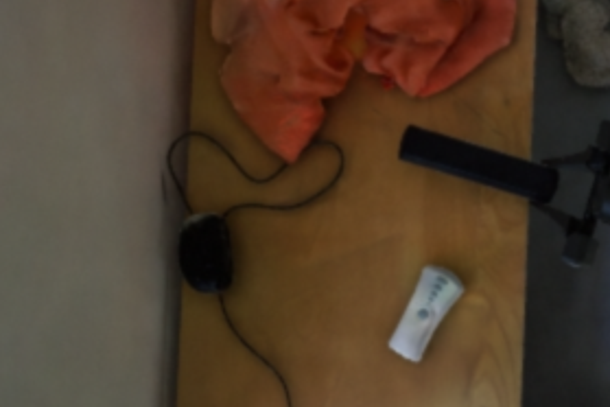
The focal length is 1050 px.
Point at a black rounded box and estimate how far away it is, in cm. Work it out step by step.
Position in the image: (213, 243)
Opposite edges: (205, 212), (205, 292)
Apparent span = 292 - 212 = 80 px
Real span ≈ 10.8 cm
Depth = focal length · real span / apparent span = 1050 · 10.8 / 80 = 141.8 cm
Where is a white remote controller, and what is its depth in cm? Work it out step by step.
Position in the image: (412, 338)
Opposite edges: (405, 356), (448, 270)
Apparent span = √((448 - 405)² + (356 - 270)²) = 96 px
Real span ≈ 12.8 cm
Depth = focal length · real span / apparent span = 1050 · 12.8 / 96 = 140.0 cm
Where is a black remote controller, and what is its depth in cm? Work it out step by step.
Position in the image: (501, 171)
Opposite edges: (400, 140), (557, 188)
Apparent span = √((557 - 400)² + (188 - 140)²) = 164 px
Real span ≈ 21.3 cm
Depth = focal length · real span / apparent span = 1050 · 21.3 / 164 = 136.4 cm
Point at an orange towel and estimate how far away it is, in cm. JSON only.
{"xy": [427, 33], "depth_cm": 138.1}
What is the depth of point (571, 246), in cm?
132.1
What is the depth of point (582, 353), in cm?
164.1
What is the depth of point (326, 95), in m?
1.428
